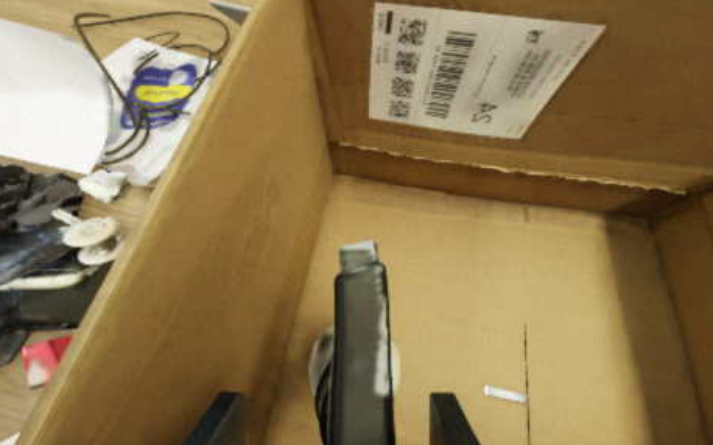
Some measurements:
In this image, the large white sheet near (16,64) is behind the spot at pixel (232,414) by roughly 28 centimetres.
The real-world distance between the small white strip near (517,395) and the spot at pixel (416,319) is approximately 13 centimetres.
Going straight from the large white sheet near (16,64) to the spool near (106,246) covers 27 centimetres.
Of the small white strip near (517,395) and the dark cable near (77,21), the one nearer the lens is the small white strip.
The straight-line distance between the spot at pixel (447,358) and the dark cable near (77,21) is 63 centimetres.
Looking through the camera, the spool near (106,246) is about 34 centimetres away.
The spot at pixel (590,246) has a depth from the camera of 35 centimetres.
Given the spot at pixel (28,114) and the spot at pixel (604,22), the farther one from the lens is the spot at pixel (28,114).
